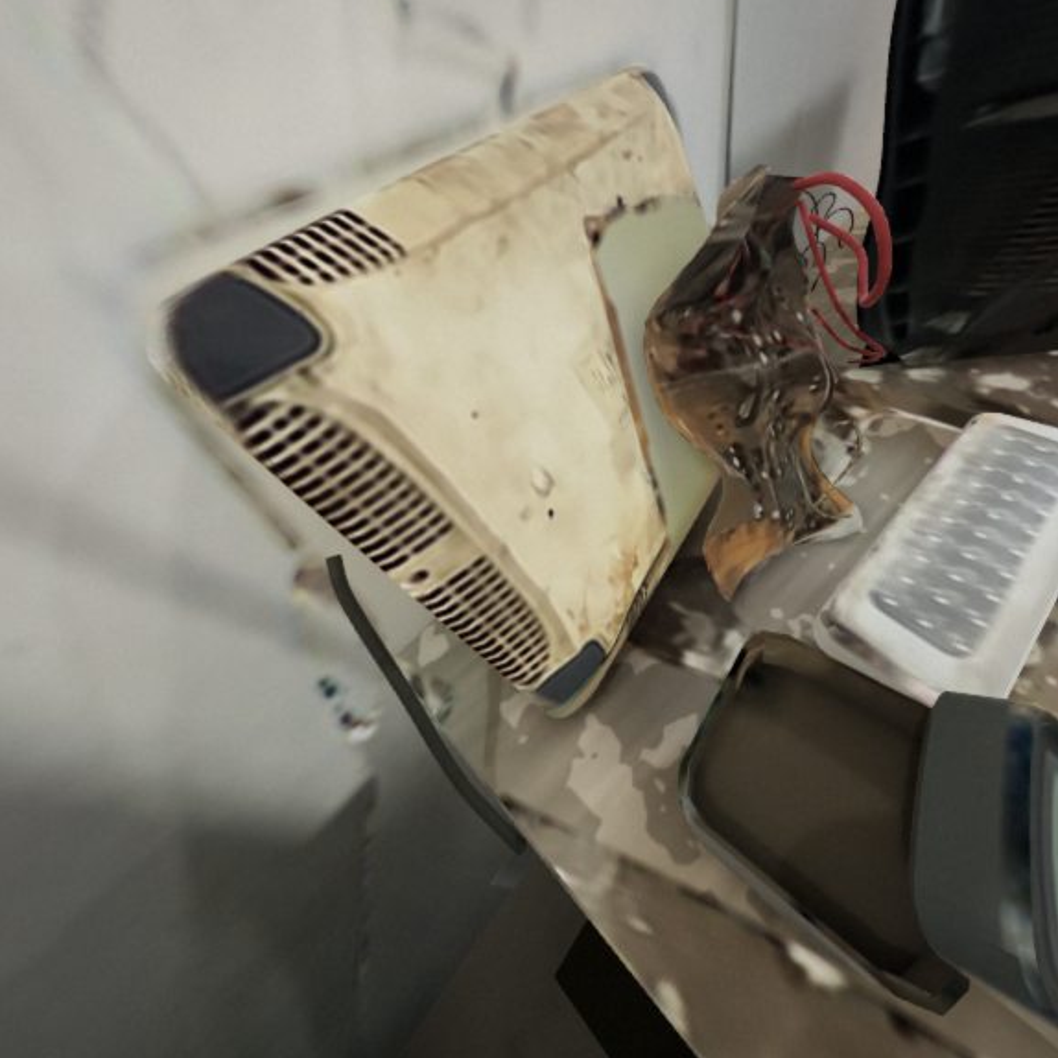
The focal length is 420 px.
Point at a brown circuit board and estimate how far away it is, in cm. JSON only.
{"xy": [736, 376], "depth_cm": 27.2}
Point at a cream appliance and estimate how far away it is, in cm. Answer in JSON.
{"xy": [509, 522], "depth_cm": 21.5}
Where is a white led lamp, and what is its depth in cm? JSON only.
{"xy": [1016, 504], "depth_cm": 27.4}
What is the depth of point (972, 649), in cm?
22.2
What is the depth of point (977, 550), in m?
0.258
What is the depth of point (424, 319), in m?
0.189
